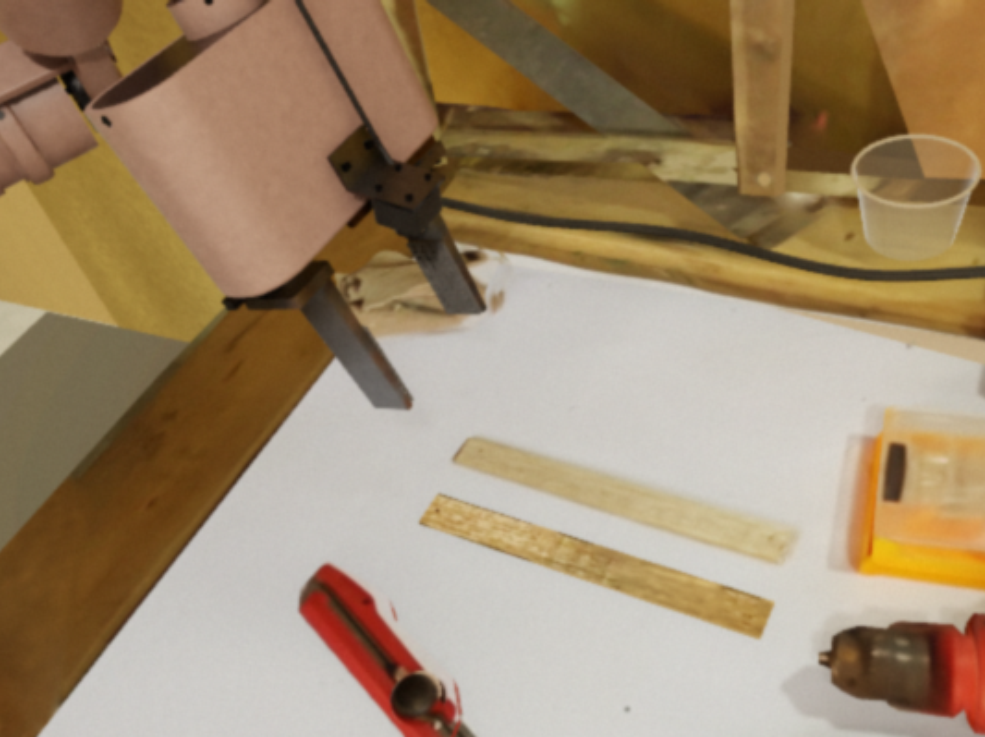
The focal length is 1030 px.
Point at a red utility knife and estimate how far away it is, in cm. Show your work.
Location: (379, 664)
Endpoints: (360, 685), (414, 639)
Apparent span = sqrt((414 - 360)^2 + (685 - 639)^2) = 71 px
Physical span: about 3.5 cm
Depth = focal length * physical span / apparent span = 1030 * 3.5 / 71 = 50.8 cm
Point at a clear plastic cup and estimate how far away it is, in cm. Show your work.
Location: (917, 172)
Endpoints: (915, 135), (915, 260)
Apparent span = 260 - 135 = 125 px
Physical span: about 8.5 cm
Depth = focal length * physical span / apparent span = 1030 * 8.5 / 125 = 70.0 cm
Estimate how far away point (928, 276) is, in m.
0.63
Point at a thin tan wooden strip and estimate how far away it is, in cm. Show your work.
Location: (566, 553)
Endpoints: (425, 510), (766, 620)
Apparent span = sqrt((766 - 425)^2 + (620 - 510)^2) = 358 px
Physical span: about 20.6 cm
Depth = focal length * physical span / apparent span = 1030 * 20.6 / 358 = 59.3 cm
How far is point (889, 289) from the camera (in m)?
0.65
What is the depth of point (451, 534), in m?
0.59
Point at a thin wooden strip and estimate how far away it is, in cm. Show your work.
Location: (660, 507)
Endpoints: (462, 446), (790, 547)
Apparent span = sqrt((790 - 462)^2 + (547 - 446)^2) = 343 px
Physical span: about 20.8 cm
Depth = focal length * physical span / apparent span = 1030 * 20.8 / 343 = 62.5 cm
